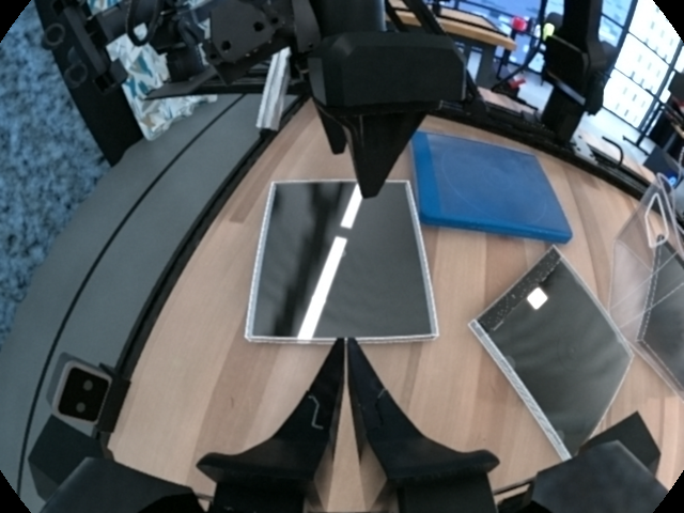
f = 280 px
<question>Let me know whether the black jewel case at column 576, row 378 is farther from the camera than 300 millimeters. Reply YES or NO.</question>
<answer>NO</answer>
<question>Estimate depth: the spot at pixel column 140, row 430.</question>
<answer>133 millimeters</answer>
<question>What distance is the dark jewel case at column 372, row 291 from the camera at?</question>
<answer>185 millimeters</answer>
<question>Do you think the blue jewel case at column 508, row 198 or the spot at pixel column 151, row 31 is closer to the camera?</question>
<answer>the spot at pixel column 151, row 31</answer>
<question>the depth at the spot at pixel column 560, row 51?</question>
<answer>191 millimeters</answer>
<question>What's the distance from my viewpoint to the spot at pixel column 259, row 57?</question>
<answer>119 millimeters</answer>
